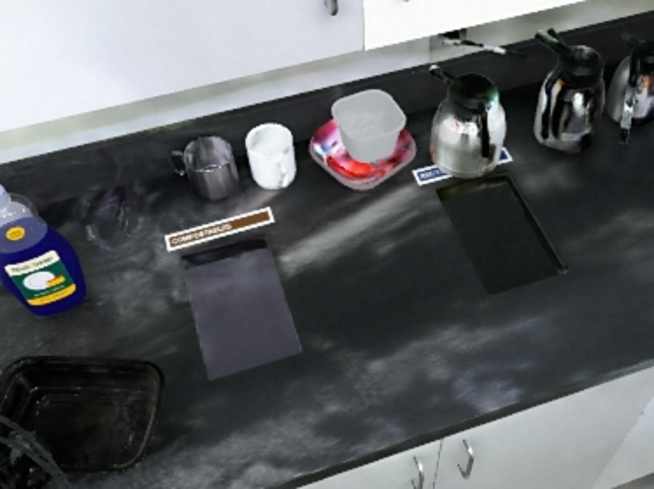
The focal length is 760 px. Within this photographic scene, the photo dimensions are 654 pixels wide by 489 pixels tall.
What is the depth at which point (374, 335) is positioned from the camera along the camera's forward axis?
1.167 metres

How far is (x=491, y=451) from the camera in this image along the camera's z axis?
4.096 feet

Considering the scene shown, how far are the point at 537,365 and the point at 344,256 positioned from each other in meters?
0.352

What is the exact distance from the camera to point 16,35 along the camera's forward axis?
73.1cm

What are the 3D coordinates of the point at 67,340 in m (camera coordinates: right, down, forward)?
(-0.392, 0.145, 1.194)

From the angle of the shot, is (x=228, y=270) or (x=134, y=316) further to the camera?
(x=228, y=270)

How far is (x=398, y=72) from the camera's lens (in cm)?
135.9

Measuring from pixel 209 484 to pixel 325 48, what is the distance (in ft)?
1.966

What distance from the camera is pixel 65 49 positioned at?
2.485ft

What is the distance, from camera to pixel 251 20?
0.790 metres

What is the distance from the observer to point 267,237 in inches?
50.67

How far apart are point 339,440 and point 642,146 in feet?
2.552

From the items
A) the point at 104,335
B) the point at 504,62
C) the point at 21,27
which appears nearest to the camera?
the point at 21,27

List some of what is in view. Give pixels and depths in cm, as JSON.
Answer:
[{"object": "blue dish soap bottle", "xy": [42, 267], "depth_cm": 112.8}, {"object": "steel coffee pot", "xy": [646, 86], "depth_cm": 131.6}]

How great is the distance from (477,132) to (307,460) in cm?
58.6

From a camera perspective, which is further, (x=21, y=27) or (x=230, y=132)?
(x=230, y=132)

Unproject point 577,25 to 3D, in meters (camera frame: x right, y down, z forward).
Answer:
(0.476, -0.416, 1.404)

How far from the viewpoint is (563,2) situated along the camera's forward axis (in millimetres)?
892
